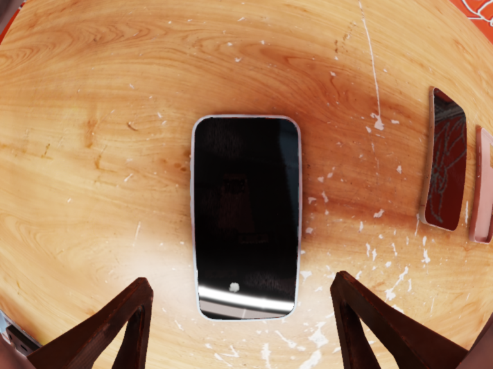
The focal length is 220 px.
In the left-right direction, the black phone at pixel (232, 193) is displaced from the claw by 5 mm left.
The gripper is lined up with the point at (73, 187) once it moves 144 mm left and 19 mm up.
For the TCP to aim directly at the point at (241, 357), the required in-plane correction is 2 mm left and 120 mm down.
From the lens, the black phone at pixel (232, 193) is about 142 mm away.
The point at (73, 187) has a depth from the camera of 147 mm.
The gripper is lined up with the point at (229, 132) once it moves 7 mm left and 54 mm up.
Along the tool axis, the point at (229, 132) sits beyond the tool tip by 83 mm.
